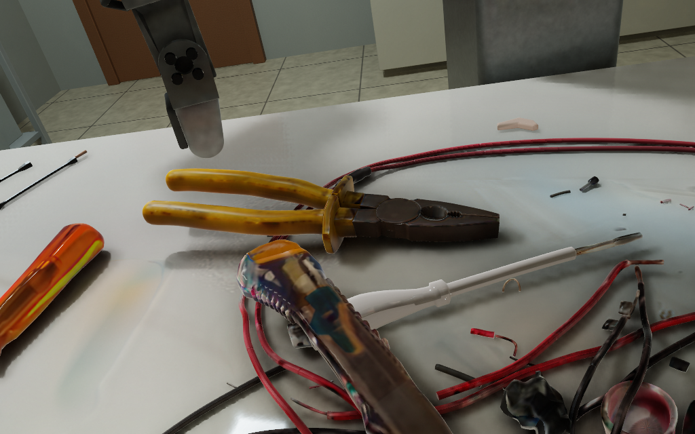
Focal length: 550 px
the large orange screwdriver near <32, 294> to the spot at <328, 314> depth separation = 67 mm
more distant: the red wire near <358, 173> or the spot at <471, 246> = The red wire near <358, 173>
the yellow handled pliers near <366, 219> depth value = 322 mm
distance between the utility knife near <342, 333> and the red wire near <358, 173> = 169 mm
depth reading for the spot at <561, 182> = 354 mm
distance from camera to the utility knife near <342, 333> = 243 mm
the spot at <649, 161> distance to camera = 358 mm
